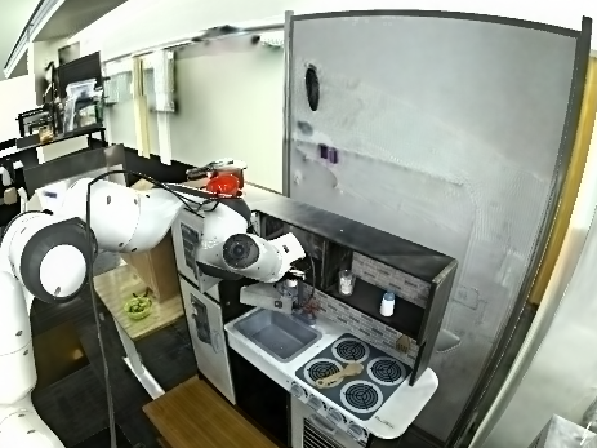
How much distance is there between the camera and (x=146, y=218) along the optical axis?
0.542 metres

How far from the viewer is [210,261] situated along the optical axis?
2.358ft

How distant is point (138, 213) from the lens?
529 millimetres

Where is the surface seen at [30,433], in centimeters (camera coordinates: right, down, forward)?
(-42.0, 29.7, 37.3)

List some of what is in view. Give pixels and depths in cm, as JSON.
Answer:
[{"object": "fridge door", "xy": [203, 331], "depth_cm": 130.8}, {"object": "sink basin", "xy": [271, 333], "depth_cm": 120.5}]

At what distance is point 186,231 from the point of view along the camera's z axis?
44.88 inches

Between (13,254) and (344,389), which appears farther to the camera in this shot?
(344,389)

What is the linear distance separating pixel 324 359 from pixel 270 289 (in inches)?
13.36

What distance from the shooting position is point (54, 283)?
37.3cm

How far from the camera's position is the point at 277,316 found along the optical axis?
1225 millimetres

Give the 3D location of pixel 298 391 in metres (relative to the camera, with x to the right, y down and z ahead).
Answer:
(-0.004, 0.475, 0.942)

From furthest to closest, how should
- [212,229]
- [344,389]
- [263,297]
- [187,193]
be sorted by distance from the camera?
[344,389] → [263,297] → [212,229] → [187,193]

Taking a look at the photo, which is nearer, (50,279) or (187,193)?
(50,279)

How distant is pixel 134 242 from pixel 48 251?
17.6 centimetres

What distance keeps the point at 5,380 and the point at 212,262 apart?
45.5cm

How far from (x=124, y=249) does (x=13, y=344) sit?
0.235 meters

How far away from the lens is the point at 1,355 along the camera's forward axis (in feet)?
1.146

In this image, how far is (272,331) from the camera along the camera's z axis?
3.995 ft
